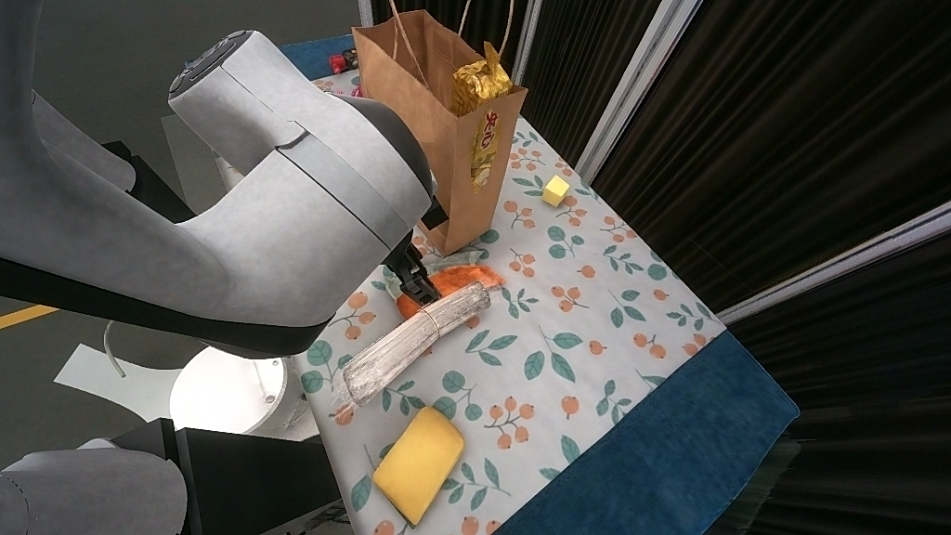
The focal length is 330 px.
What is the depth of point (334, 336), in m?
0.462
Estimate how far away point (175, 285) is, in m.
0.126
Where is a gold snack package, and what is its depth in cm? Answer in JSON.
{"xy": [493, 81], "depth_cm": 36.0}
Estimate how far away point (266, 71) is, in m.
0.197
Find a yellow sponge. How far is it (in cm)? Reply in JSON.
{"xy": [402, 475], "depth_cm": 36.7}
